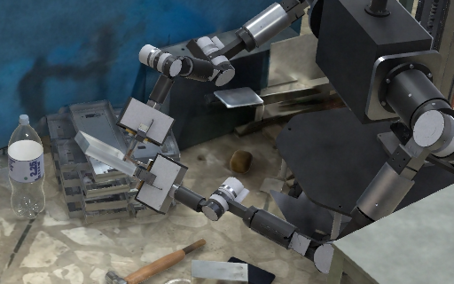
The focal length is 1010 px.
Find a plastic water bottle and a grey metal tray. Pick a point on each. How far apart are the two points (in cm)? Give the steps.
Plastic water bottle: pixel (30, 153), depth ~ 301.6 cm
Grey metal tray: pixel (66, 123), depth ~ 330.7 cm
Offset in the image plane ~ 11.4 cm
Depth offset = 330.7 - 301.6 = 29.1 cm
Straight-line distance = sqrt(offset in the image plane**2 + depth offset**2) = sqrt(11.4**2 + 29.1**2) = 31.3 cm
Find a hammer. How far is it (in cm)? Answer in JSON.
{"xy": [176, 255], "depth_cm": 305.2}
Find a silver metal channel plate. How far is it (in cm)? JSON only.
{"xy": [91, 150], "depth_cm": 255.9}
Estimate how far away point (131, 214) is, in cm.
323.7
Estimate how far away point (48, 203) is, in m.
3.247
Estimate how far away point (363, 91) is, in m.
2.694
